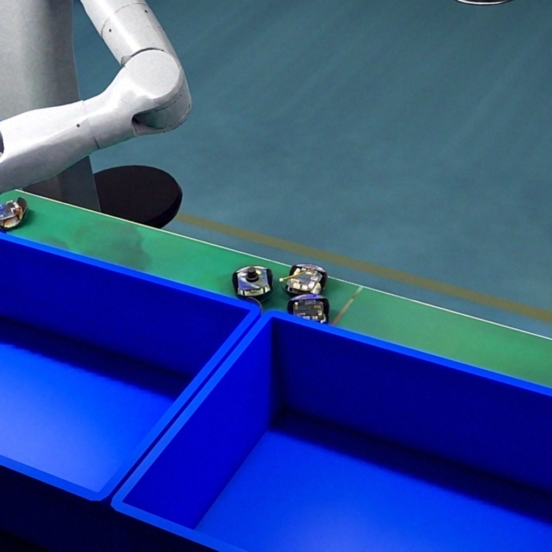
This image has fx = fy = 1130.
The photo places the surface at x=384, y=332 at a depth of 5.8 ft.
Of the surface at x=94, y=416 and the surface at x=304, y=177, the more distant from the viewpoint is the surface at x=304, y=177.
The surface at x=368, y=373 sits 4.1 ft from the camera.
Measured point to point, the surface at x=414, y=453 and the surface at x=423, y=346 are 1.6 ft apart.
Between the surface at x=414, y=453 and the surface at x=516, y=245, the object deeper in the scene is the surface at x=516, y=245.
